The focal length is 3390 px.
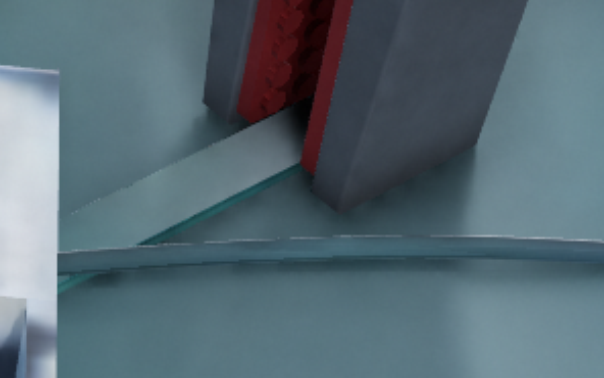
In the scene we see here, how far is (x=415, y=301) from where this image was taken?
0.37 metres

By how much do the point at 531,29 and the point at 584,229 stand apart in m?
0.04

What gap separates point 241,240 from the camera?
37.4 cm

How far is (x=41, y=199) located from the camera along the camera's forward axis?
0.23m

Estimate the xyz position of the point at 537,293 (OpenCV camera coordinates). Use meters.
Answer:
(0.026, 0.012, 0.376)

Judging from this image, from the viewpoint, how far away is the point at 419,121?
37.8cm

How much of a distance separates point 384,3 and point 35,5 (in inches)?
2.23

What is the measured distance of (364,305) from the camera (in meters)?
0.37

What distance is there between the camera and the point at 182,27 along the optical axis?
402 mm

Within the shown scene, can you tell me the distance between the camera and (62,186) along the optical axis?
0.38 metres

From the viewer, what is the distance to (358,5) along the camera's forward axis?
0.36 m

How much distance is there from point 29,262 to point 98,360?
12.7cm

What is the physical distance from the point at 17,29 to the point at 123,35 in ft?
0.04

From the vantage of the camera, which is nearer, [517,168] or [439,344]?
[439,344]

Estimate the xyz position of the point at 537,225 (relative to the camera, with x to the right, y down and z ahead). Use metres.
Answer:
(0.027, 0.004, 0.384)

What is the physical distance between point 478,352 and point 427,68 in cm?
3.2

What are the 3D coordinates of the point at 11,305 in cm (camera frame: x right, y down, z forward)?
(-1.9, 0.8, 22.7)

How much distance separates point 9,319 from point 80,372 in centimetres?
12.7

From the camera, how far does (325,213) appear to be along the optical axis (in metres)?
0.38
